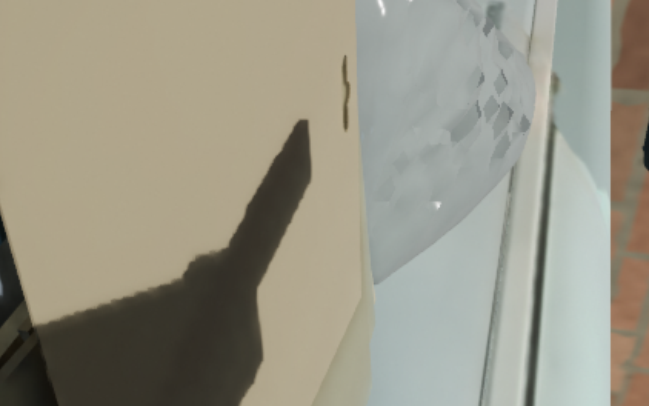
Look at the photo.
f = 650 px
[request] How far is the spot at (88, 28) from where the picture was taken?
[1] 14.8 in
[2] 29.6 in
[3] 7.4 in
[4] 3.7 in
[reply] 4
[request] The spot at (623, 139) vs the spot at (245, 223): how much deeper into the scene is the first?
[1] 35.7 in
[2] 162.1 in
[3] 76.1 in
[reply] 1
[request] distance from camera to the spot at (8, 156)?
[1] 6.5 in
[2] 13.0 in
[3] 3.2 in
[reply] 3
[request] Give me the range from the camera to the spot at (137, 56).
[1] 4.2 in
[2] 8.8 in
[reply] 1
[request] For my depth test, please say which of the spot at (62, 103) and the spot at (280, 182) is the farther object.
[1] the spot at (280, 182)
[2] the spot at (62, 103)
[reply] 1
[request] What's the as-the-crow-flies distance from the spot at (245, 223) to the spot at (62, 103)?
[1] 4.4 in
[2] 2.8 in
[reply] 2
